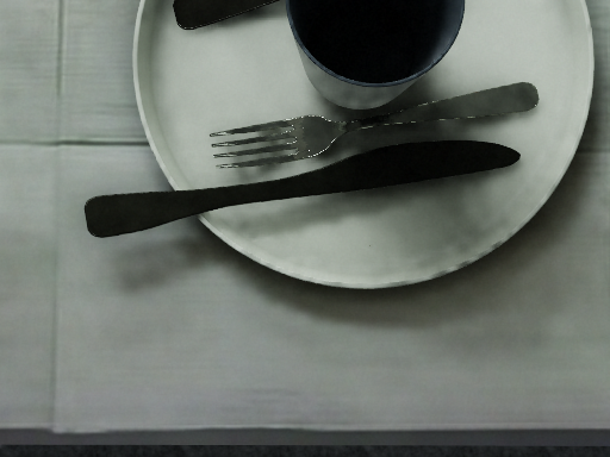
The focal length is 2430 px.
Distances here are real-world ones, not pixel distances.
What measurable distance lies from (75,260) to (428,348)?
0.199 metres

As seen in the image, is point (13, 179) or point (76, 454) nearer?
point (13, 179)

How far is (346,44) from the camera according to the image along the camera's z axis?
4.399 feet

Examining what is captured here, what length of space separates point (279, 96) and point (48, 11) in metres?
0.137

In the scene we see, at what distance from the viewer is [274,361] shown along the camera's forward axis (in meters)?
1.327

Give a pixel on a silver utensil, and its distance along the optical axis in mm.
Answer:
(470, 105), 1335 mm

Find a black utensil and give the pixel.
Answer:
(397, 163)

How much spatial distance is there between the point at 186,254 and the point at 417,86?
0.518ft

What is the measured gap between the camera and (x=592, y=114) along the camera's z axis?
53.05 inches

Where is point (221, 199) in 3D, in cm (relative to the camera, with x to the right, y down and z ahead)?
(-4.5, -1.6, 130.9)

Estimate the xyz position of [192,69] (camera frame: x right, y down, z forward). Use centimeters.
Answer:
(-6.2, -8.8, 134.0)

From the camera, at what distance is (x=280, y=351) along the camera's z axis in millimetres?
1327

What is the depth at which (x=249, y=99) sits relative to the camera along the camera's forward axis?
1.339 meters

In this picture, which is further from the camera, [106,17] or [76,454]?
[76,454]

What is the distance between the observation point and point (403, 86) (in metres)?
1.220

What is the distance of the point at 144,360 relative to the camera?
1325mm

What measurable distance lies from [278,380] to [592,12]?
0.270 meters

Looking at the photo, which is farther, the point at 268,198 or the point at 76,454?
the point at 76,454

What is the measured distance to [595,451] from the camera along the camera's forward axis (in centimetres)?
212.7
